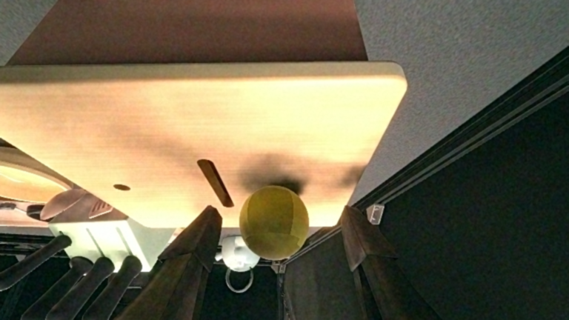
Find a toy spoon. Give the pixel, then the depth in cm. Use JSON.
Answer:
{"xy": [70, 195], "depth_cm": 22.7}

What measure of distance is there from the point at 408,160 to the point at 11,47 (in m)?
0.394

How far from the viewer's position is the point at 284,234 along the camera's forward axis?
0.374ft

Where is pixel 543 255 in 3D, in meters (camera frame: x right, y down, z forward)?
(0.207, 0.077, 0.208)

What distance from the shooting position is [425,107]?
0.246 metres

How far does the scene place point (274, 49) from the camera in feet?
0.318

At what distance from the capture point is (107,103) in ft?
0.278

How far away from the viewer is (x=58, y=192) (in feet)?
1.210

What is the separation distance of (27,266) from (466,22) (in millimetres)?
357

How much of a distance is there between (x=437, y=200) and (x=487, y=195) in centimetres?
6.2

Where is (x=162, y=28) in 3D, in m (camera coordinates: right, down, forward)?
(-0.049, -0.053, 0.105)

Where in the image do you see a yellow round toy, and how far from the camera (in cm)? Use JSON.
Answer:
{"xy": [272, 218], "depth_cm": 11.2}

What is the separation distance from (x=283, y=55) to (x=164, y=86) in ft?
0.140

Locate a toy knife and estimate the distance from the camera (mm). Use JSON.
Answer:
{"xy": [63, 242], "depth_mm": 221}

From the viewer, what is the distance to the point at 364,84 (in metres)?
0.078

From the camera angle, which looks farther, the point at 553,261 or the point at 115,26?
the point at 553,261

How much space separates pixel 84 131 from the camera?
0.098 metres

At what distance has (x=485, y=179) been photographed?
262 mm

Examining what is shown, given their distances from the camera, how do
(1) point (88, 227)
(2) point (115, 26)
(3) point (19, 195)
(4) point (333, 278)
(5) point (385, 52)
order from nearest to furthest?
(2) point (115, 26) → (5) point (385, 52) → (1) point (88, 227) → (3) point (19, 195) → (4) point (333, 278)

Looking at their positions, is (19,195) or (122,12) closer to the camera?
(122,12)
